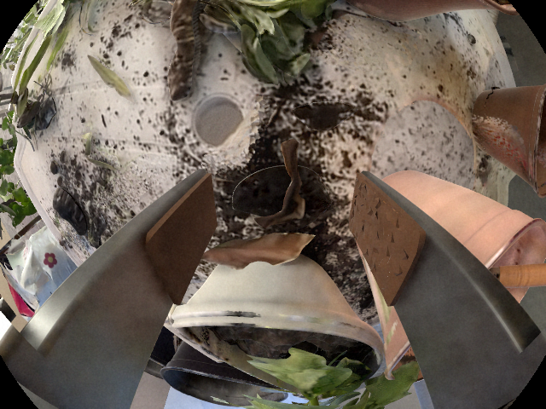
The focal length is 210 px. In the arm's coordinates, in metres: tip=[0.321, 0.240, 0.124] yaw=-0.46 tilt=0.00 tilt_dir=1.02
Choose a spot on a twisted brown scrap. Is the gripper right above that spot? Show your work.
Twisted brown scrap: at (292, 196)
Spot straight below the gripper: (281, 156)
Gap right in the image ≈ 0.008 m
Gap up in the image ≈ -0.033 m
Image right, in the arm's axes = (cos(yaw), sin(yaw)) = (cos(-0.46), sin(-0.46)) = (0.896, -0.444)
Image up, in the arm's axes = (-sin(yaw), cos(yaw)) = (0.444, 0.896)
Move = gap right · image right + gap up · image up = 0.008 · (0.896, -0.444) + (-0.033) · (0.444, 0.896) = (-0.007, -0.033) m
Target = tip + move = (0.321, 0.240) + (-0.007, -0.033) = (0.314, 0.207) m
Distance to move = √((-0.007)² + (-0.033)²) = 0.034 m
Lined up (within 0.02 m)? 0.034 ≥ 0.02, so no
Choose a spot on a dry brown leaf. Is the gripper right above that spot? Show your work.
Dry brown leaf: at (291, 246)
Spot straight below the gripper: (281, 156)
Gap right in the image ≈ 0.009 m
Gap up in the image ≈ -0.075 m
Image right, in the arm's axes = (cos(yaw), sin(yaw)) = (cos(-0.46), sin(-0.46)) = (0.896, -0.444)
Image up, in the arm's axes = (-sin(yaw), cos(yaw)) = (0.444, 0.896)
Move = gap right · image right + gap up · image up = 0.009 · (0.896, -0.444) + (-0.075) · (0.444, 0.896) = (-0.025, -0.071) m
Target = tip + move = (0.321, 0.240) + (-0.025, -0.071) = (0.296, 0.169) m
Distance to move = √((-0.025)² + (-0.071)²) = 0.075 m
Lined up (within 0.02 m)? 0.075 ≥ 0.02, so no
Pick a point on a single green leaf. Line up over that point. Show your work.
Single green leaf: at (107, 74)
Spot straight below the gripper: (281, 156)
Gap right in the image ≈ -0.167 m
Gap up in the image ≈ 0.094 m
Image right, in the arm's axes = (cos(yaw), sin(yaw)) = (cos(-0.46), sin(-0.46)) = (0.896, -0.444)
Image up, in the arm's axes = (-sin(yaw), cos(yaw)) = (0.444, 0.896)
Move = gap right · image right + gap up · image up = -0.167 · (0.896, -0.444) + 0.094 · (0.444, 0.896) = (-0.108, 0.158) m
Target = tip + move = (0.321, 0.240) + (-0.108, 0.158) = (0.213, 0.398) m
Distance to move = √((-0.108)² + 0.158²) = 0.191 m
Already lined up (within 0.02 m)? 0.191 ≥ 0.02, so no
